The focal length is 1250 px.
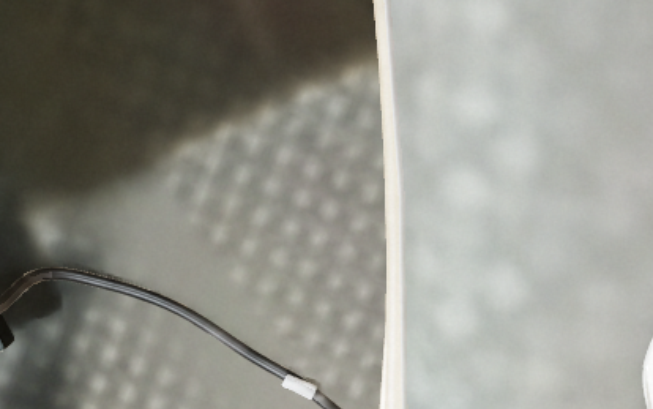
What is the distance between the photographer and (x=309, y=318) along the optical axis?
105.4 centimetres

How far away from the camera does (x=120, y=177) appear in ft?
3.433

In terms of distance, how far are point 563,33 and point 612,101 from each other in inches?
0.98

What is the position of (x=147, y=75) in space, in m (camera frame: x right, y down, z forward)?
(-0.139, -0.102, 1.024)

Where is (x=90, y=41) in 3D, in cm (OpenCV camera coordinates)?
(-18.1, -12.7, 102.4)

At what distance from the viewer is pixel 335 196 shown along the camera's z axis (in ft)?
3.370

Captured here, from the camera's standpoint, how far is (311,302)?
1.051m

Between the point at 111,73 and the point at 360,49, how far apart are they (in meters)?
0.197

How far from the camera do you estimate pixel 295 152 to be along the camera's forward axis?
102.3cm

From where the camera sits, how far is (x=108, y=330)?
3.540 feet

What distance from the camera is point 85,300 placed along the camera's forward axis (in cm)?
107.5

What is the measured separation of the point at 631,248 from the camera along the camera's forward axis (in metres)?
0.374

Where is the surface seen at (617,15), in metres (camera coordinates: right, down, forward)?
(0.086, -0.056, 0.366)

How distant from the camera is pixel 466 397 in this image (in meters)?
0.402
